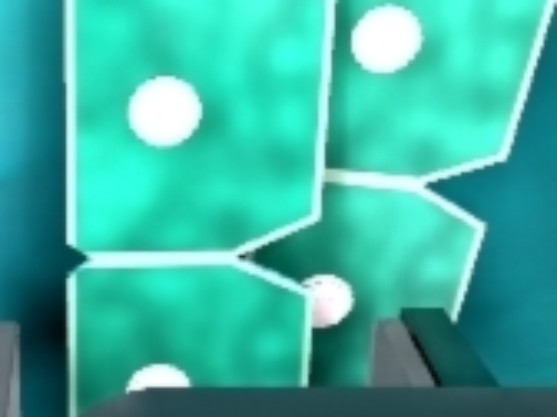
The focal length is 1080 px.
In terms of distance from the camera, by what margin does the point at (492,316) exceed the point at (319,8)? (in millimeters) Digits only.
28
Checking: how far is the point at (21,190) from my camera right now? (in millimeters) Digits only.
108
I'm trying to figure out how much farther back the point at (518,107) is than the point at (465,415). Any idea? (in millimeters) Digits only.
91
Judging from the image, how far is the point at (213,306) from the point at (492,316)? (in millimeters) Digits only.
36
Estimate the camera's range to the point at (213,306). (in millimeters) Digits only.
105
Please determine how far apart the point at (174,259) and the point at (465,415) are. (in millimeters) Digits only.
84
